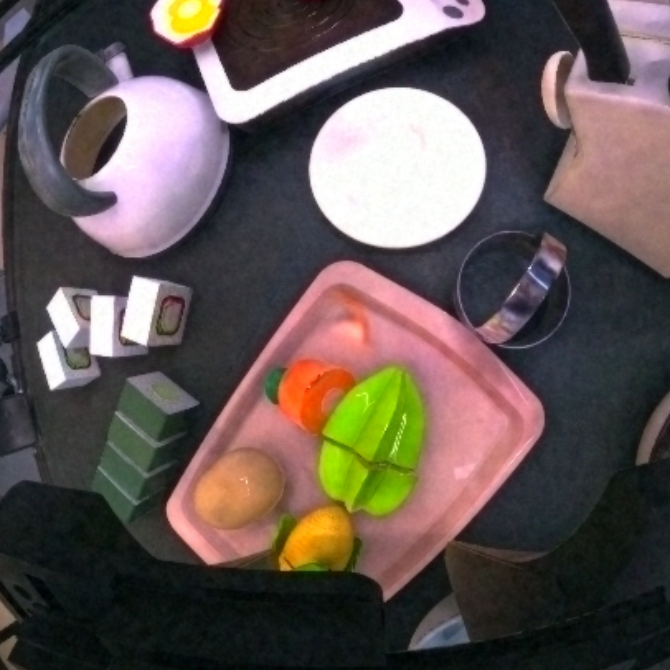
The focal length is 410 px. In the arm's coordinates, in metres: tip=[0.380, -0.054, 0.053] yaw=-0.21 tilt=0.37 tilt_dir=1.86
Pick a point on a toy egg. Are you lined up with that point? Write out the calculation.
Toy egg: at (236, 485)
Spot straight below the gripper: (377, 505)
Gap right in the picture ≈ -0.072 m
Gap up in the picture ≈ 0.010 m
Picture right, in the arm's axes = (cos(yaw), sin(yaw)) = (cos(-0.21), sin(-0.21)) = (0.978, -0.208)
Picture up, in the arm's axes = (-sin(yaw), cos(yaw)) = (0.208, 0.978)
Move = gap right × picture right + gap up × picture up = -0.072 × (0.978, -0.208) + 0.010 × (0.208, 0.978) = (-0.068, 0.025) m
Goal = tip + move = (0.380, -0.054) + (-0.068, 0.025) = (0.312, -0.029) m
Distance to move = √((-0.068)² + 0.025²) = 0.072 m
Lined up (within 0.02 m)? 0.072 ≥ 0.02, so no
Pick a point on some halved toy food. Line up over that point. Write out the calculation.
Halved toy food: at (203, 4)
Spot straight below the gripper: (377, 505)
Gap right in the picture ≈ -0.092 m
Gap up in the picture ≈ 0.293 m
Picture right, in the arm's axes = (cos(yaw), sin(yaw)) = (cos(-0.21), sin(-0.21)) = (0.978, -0.208)
Picture up, in the arm's axes = (-sin(yaw), cos(yaw)) = (0.208, 0.978)
Move = gap right × picture right + gap up × picture up = -0.092 × (0.978, -0.208) + 0.293 × (0.208, 0.978) = (-0.029, 0.306) m
Goal = tip + move = (0.380, -0.054) + (-0.029, 0.306) = (0.351, 0.252) m
Distance to move = √((-0.029)² + 0.306²) = 0.307 m
Already lined up (within 0.02 m)? 0.307 ≥ 0.02, so no
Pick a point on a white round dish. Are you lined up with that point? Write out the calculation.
White round dish: at (411, 146)
Spot straight below the gripper: (377, 505)
Gap right in the picture ≈ 0.024 m
Gap up in the picture ≈ 0.193 m
Picture right, in the arm's axes = (cos(yaw), sin(yaw)) = (cos(-0.21), sin(-0.21)) = (0.978, -0.208)
Picture up, in the arm's axes = (-sin(yaw), cos(yaw)) = (0.208, 0.978)
Move = gap right × picture right + gap up × picture up = 0.024 × (0.978, -0.208) + 0.193 × (0.208, 0.978) = (0.064, 0.184) m
Goal = tip + move = (0.380, -0.054) + (0.064, 0.184) = (0.444, 0.130) m
Distance to move = √(0.064² + 0.184²) = 0.195 m
Lined up (within 0.02 m)? 0.195 ≥ 0.02, so no
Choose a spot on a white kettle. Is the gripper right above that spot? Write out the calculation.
White kettle: at (137, 159)
Spot straight below the gripper: (377, 505)
Gap right in the picture ≈ -0.116 m
Gap up in the picture ≈ 0.183 m
Picture right, in the arm's axes = (cos(yaw), sin(yaw)) = (cos(-0.21), sin(-0.21)) = (0.978, -0.208)
Picture up, in the arm's axes = (-sin(yaw), cos(yaw)) = (0.208, 0.978)
Move = gap right × picture right + gap up × picture up = -0.116 × (0.978, -0.208) + 0.183 × (0.208, 0.978) = (-0.075, 0.203) m
Goal = tip + move = (0.380, -0.054) + (-0.075, 0.203) = (0.305, 0.149) m
Distance to move = √((-0.075)² + 0.203²) = 0.216 m
Lined up (within 0.02 m)? 0.216 ≥ 0.02, so no
